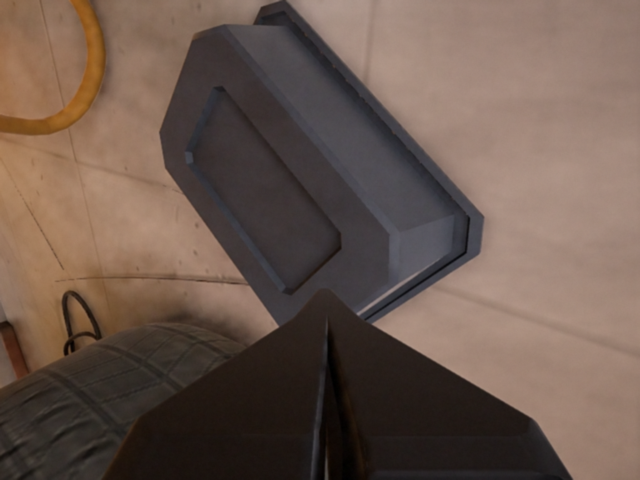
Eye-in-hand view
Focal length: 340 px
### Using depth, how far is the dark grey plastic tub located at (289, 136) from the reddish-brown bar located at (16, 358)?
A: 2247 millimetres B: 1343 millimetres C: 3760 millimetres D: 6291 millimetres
B: 1343 millimetres

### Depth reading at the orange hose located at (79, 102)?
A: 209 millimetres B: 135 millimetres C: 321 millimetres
C: 321 millimetres

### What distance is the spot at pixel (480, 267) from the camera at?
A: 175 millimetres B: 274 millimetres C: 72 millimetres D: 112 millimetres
A: 175 millimetres

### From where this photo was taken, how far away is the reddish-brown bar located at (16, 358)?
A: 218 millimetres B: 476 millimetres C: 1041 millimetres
C: 1041 millimetres

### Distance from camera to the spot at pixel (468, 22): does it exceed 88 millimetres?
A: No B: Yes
B: Yes

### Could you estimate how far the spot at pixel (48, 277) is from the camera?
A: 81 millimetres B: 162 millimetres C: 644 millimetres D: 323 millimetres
C: 644 millimetres

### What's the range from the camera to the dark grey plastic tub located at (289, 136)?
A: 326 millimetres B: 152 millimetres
B: 152 millimetres

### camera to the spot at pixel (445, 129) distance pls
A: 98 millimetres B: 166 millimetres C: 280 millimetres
B: 166 millimetres

